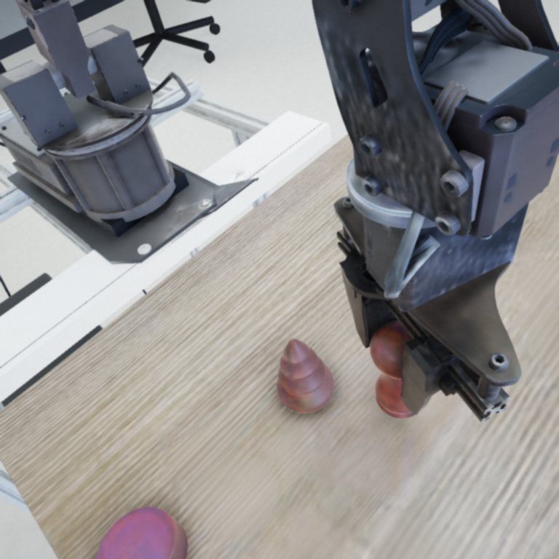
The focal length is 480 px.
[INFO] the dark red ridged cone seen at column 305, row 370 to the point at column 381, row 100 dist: 17.1 centimetres.
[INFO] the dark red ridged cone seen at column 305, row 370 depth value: 25.8 centimetres.
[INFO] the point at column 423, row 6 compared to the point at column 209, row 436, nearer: The point at column 423, row 6.
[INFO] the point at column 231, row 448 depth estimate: 27.3 centimetres.
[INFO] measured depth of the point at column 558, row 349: 27.7 centimetres.
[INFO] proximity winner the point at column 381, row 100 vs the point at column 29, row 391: The point at column 381, row 100.
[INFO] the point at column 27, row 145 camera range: 45.0 centimetres.
